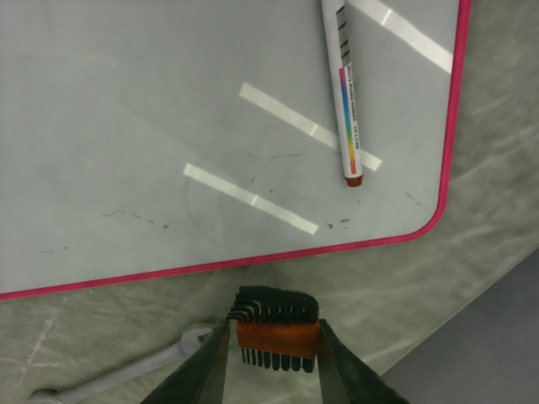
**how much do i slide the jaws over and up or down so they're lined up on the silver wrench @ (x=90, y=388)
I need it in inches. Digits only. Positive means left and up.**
[+6.5, -3.3]

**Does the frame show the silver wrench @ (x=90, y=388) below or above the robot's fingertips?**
below

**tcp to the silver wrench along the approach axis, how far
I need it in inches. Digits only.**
2.7

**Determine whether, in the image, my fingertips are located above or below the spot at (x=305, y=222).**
below

